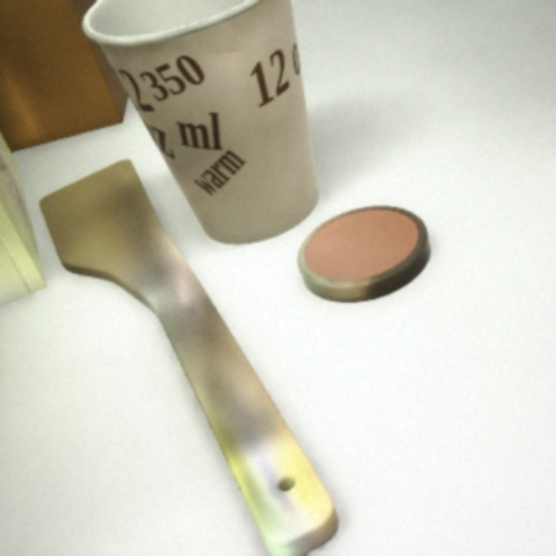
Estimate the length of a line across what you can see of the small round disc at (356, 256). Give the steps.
Actual size ≈ 5.6 cm
Edge pixels: (301, 275), (427, 233)
Apparent size = √((427 − 301)² + (275 − 233)²) = 133 px
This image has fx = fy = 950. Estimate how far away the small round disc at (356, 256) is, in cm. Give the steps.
Distance = focal length × actual size / apparent size = 950 × 5.6 / 133 = 40.0 cm
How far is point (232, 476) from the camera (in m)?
0.324
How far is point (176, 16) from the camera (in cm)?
43.6
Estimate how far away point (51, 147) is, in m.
0.567
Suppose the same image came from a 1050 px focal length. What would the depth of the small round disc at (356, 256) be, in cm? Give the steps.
Distance = focal length × actual size / apparent size = 1050 × 5.6 / 133 = 44.2 cm
